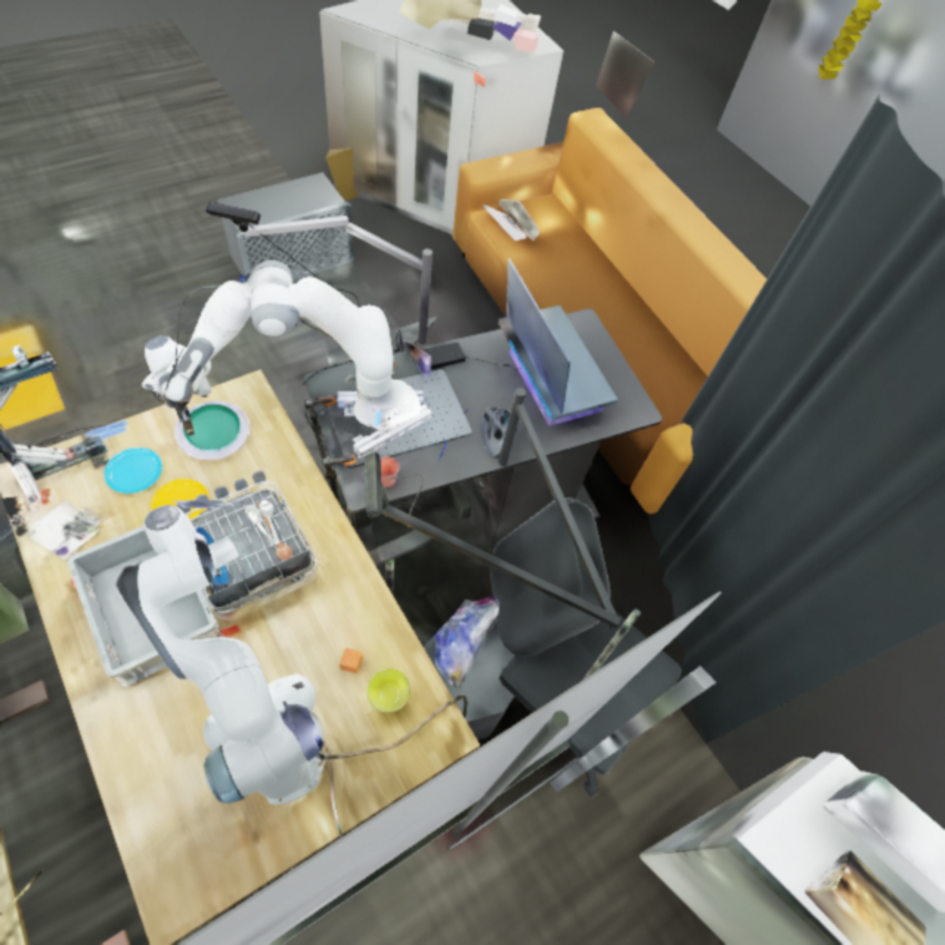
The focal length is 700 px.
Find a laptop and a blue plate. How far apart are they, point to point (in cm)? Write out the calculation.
Laptop: at (560, 366), depth ≈ 223.8 cm
Blue plate: at (127, 464), depth ≈ 229.3 cm
Gap in the image plane ≈ 145.4 cm
Depth gap = 229.3 - 223.8 = 5.5 cm
Distance = sqrt(gap in the image plane^2 + depth gap^2) = sqrt(145.4^2 + 5.5^2) = 145.5 cm
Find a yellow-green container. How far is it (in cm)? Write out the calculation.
Pixel: (389, 697)
Opposite edges: (366, 691), (410, 691)
Size in pixels = 410 - 366 = 44 px
True size ≈ 12.3 cm
Depth = focal length * true size / size in pixels = 700 * 12.3 / 44 = 195.7 cm
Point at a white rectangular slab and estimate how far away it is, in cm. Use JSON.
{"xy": [68, 530], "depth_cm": 214.7}
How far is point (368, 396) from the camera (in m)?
2.218
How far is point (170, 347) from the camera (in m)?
2.024
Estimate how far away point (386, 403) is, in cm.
226.4
